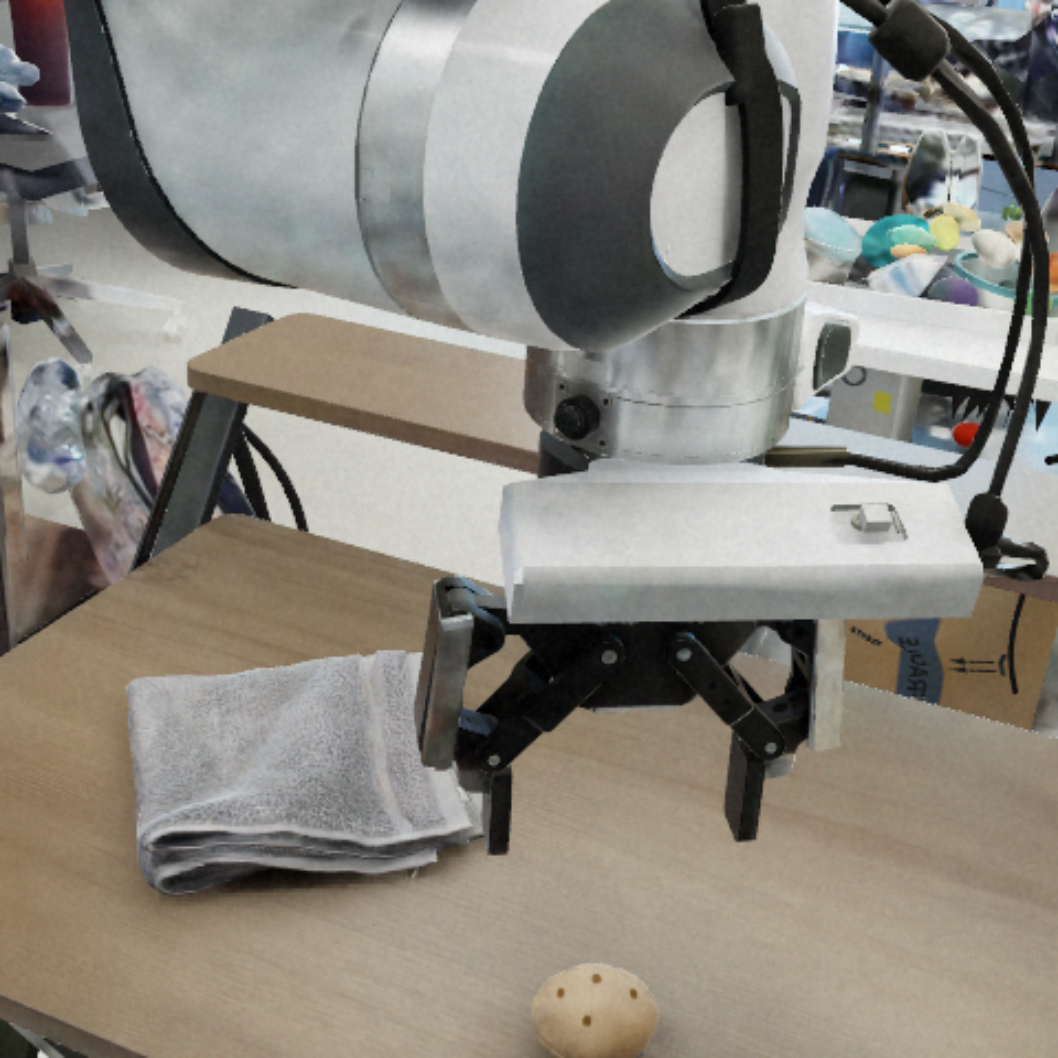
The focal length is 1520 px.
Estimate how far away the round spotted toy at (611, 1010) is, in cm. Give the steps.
Physical size ≈ 5.5 cm
Opposite edges: (531, 1010), (659, 1010)
Size in pixels = 659 − 531 = 128 px
Depth = focal length × physical size ÷ size in pixels = 1520 × 5.5 ÷ 128 = 65.3 cm
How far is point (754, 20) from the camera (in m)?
0.36
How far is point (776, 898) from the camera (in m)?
0.76
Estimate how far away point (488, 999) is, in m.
0.69
